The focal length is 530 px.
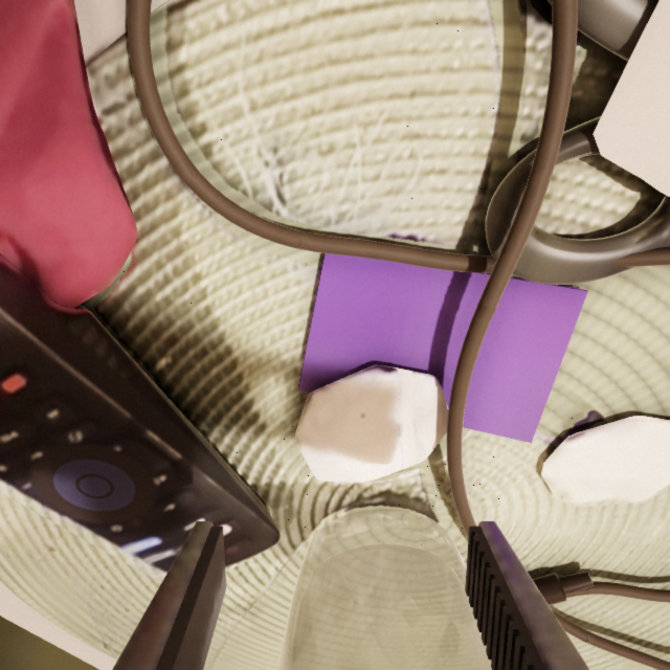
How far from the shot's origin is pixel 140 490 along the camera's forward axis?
0.625 ft

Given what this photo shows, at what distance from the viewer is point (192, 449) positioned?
0.189 m

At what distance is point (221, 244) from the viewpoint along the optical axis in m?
0.164

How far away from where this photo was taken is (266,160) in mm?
150

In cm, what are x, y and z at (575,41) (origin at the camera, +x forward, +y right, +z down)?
(11.8, 5.4, -6.6)

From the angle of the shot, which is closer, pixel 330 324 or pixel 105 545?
pixel 330 324

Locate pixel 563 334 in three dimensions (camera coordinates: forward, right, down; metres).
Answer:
(0.175, 0.076, 0.000)

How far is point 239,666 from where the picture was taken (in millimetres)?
294

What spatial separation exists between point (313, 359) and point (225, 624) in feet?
0.574

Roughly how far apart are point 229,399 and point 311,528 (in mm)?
77

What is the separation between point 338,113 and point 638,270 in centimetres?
10.5

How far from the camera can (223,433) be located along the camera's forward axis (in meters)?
0.204

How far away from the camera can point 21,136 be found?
133mm

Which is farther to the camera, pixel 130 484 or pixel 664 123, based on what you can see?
pixel 130 484

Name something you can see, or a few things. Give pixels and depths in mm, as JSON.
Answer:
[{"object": "white fabric scrap", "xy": [345, 419], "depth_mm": 187}, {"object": "dark brown cable", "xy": [507, 261], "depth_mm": 143}]

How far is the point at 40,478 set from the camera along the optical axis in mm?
185

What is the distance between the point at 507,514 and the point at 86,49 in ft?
0.734

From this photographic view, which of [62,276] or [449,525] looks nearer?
[62,276]
